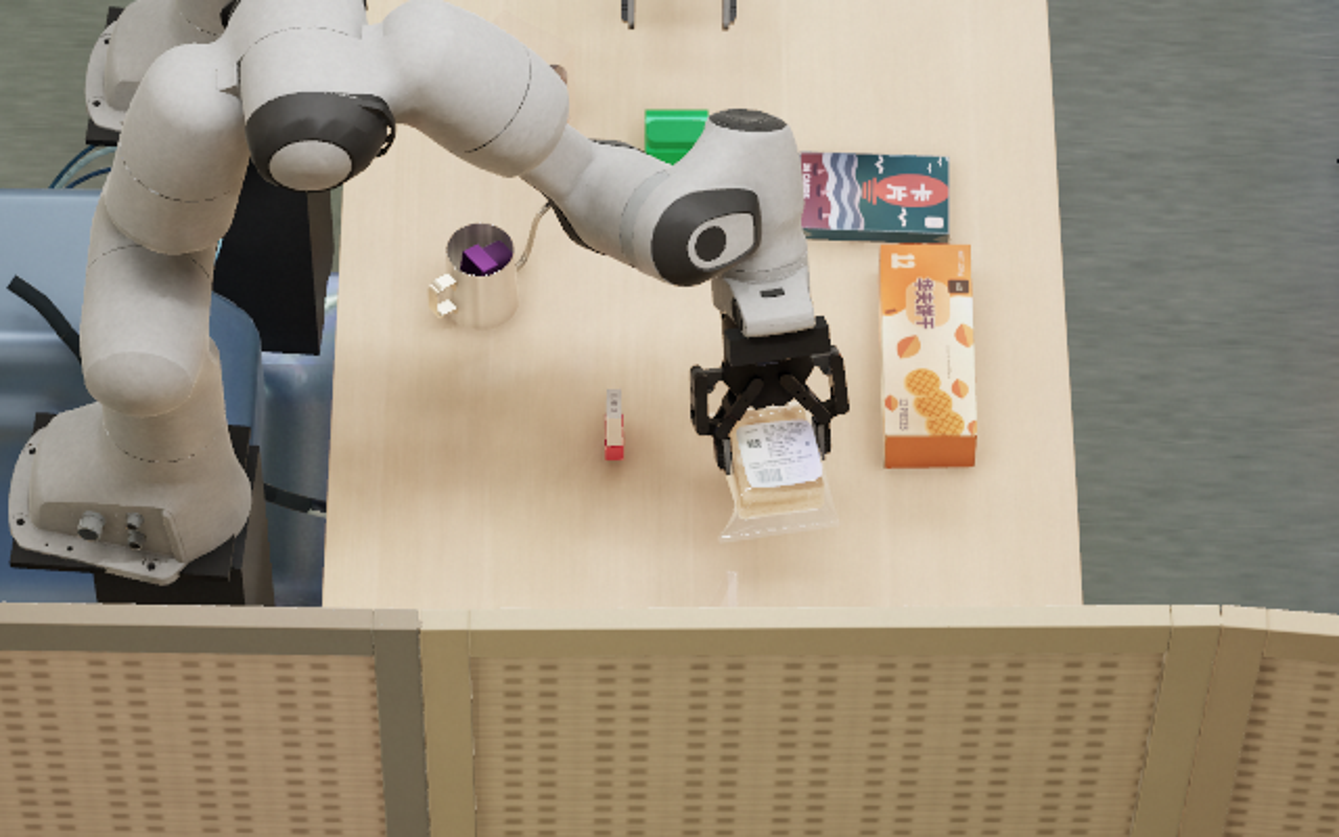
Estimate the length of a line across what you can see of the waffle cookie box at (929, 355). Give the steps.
Real size ≈ 8.9 cm
Endpoints: (880, 357), (974, 354)
Size in the image = √((974 − 880)² + (357 − 354)²) = 94 px
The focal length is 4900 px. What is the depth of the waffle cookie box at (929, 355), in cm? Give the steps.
Depth = focal length × real size ÷ size in the image = 4900 × 8.9 ÷ 94 = 463.9 cm
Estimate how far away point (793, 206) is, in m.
4.291
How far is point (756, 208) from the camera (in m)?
4.255
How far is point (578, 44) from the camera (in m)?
4.882
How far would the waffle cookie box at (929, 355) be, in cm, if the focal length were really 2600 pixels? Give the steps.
Depth = focal length × real size ÷ size in the image = 2600 × 8.9 ÷ 94 = 246.2 cm
